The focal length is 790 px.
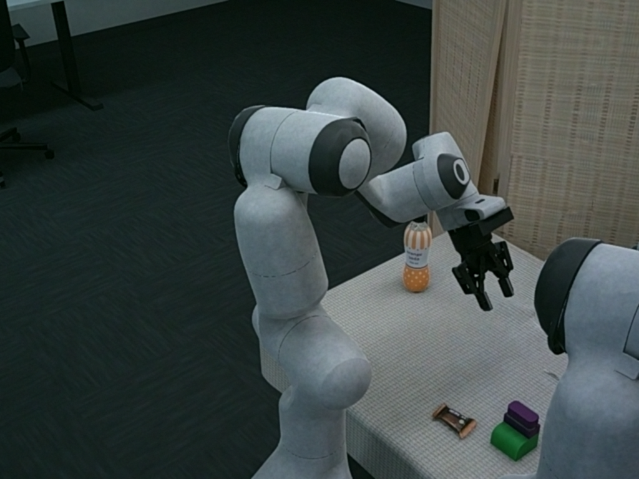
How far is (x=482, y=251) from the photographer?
1493 millimetres

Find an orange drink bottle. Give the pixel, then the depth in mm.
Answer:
[420, 249], 1858 mm

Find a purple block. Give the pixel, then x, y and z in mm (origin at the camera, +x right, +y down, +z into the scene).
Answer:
[525, 418], at (380, 330, 1449)

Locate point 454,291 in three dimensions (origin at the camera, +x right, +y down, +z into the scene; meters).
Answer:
(0.332, 0.128, 1.929)

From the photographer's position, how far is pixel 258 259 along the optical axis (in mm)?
1071

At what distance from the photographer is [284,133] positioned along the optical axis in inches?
41.15

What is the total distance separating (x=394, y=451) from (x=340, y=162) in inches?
28.39

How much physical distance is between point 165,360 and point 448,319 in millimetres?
1356

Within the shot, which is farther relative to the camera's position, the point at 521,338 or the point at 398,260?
the point at 398,260

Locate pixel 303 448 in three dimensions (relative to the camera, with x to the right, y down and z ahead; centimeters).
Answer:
(-2.6, 34.1, 128.2)

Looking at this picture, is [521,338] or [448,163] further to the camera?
[521,338]

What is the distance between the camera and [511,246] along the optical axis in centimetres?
209.8

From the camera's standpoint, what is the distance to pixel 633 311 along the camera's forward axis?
2.337 ft

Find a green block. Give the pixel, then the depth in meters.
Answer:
(507,438), 1.467 meters

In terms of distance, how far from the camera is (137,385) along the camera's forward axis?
2739 mm

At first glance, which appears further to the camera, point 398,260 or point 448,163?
point 398,260

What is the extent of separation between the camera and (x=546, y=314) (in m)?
0.770

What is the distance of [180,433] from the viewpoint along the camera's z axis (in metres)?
2.539

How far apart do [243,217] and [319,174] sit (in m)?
0.120

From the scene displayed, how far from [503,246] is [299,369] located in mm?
556
